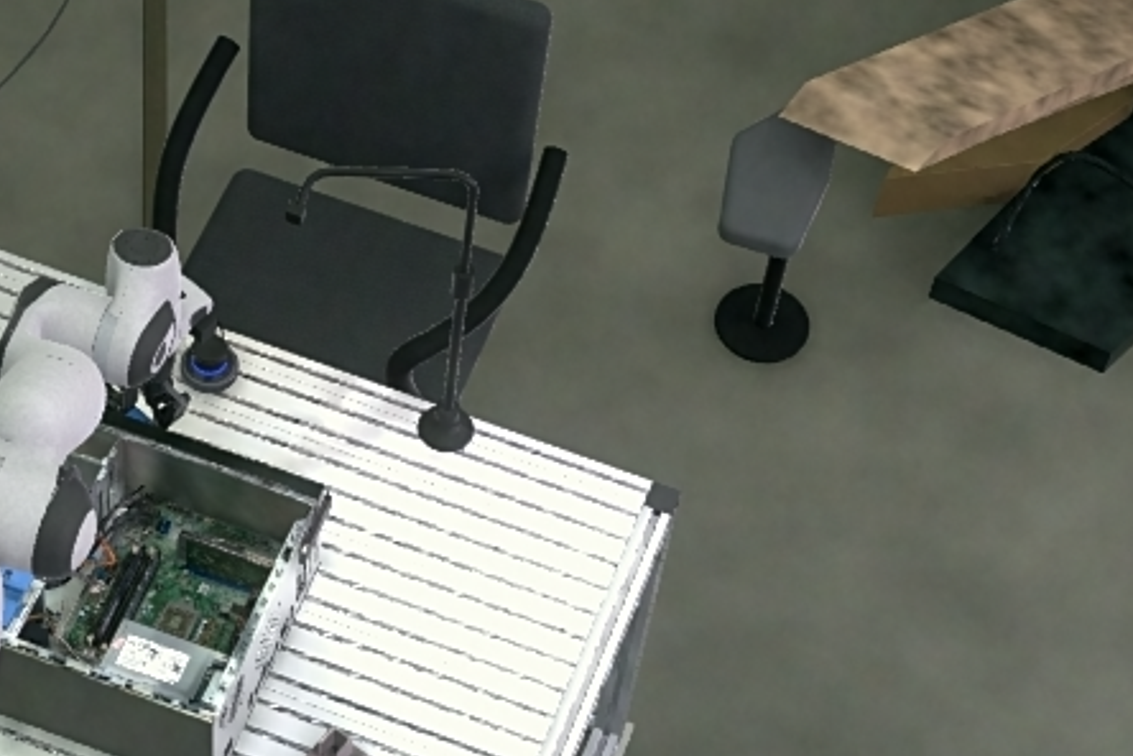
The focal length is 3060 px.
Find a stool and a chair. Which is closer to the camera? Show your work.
Stool: pixel (761, 328), depth ≈ 505.7 cm
Chair: pixel (381, 83), depth ≈ 434.7 cm
Comparison: 434.7 < 505.7
Answer: chair
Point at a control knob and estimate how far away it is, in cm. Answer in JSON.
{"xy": [202, 369], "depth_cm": 401.1}
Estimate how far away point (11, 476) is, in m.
3.17
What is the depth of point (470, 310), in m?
4.25
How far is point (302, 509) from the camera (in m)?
3.81
